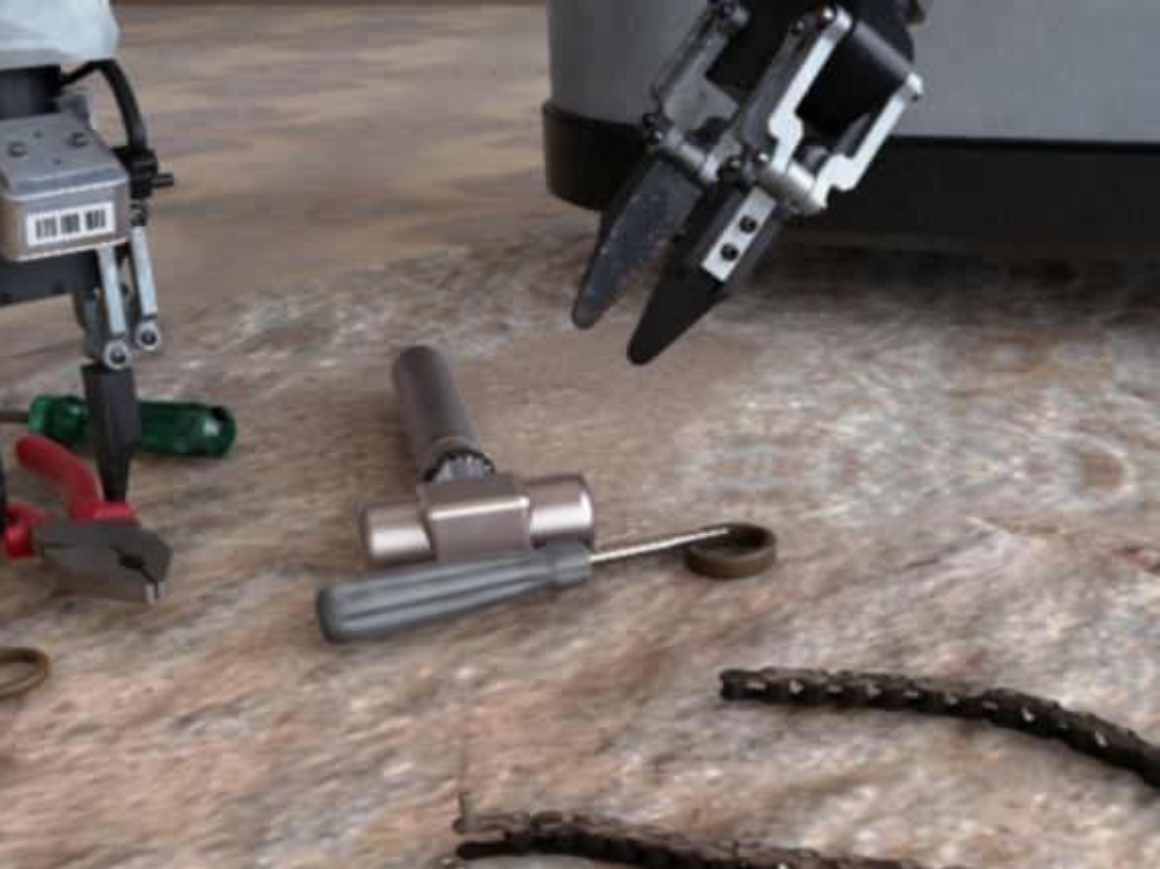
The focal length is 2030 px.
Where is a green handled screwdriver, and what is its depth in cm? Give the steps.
Pixel: (166, 431)
Edges: (183, 458), (188, 400)
Apparent span = √((188 − 183)² + (458 − 400)²) = 58 px
True span ≈ 2.4 cm
Depth = focal length × true span / apparent span = 2030 × 2.4 / 58 = 84.0 cm
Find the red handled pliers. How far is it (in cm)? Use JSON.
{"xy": [118, 564], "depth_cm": 67.7}
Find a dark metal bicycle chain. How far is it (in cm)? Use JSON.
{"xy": [1078, 728], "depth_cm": 54.4}
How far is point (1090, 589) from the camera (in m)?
0.648
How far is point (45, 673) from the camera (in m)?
0.649
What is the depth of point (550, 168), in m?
1.063
